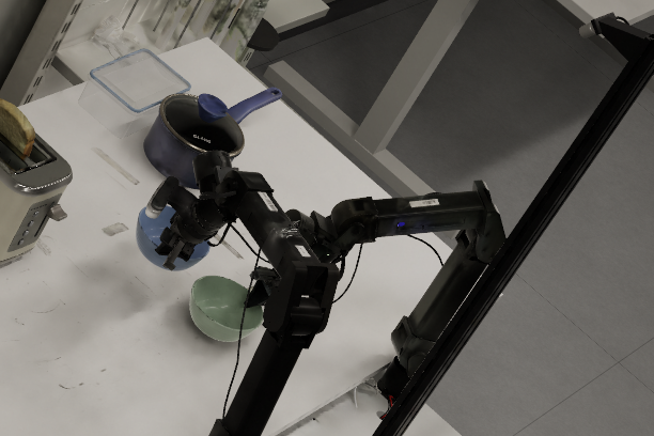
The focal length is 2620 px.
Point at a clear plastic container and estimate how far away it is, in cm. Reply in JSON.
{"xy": [139, 75], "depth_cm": 483.5}
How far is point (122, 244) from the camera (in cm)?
454.8
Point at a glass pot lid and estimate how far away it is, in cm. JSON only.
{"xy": [199, 118], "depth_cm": 476.2}
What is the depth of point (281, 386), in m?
4.081
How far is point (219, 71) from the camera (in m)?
5.131
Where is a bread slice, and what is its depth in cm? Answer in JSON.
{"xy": [13, 121], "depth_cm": 426.1}
